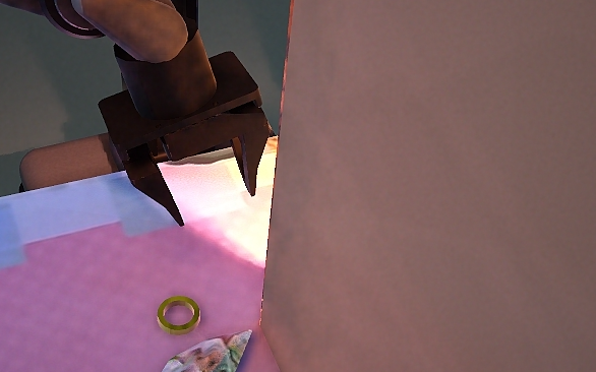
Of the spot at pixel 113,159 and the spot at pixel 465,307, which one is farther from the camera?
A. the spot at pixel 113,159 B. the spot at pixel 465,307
A
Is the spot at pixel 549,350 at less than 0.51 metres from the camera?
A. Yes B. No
A
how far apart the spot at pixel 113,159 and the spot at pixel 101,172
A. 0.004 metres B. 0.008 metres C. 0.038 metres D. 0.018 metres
C
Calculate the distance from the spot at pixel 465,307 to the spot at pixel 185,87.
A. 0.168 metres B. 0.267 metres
B
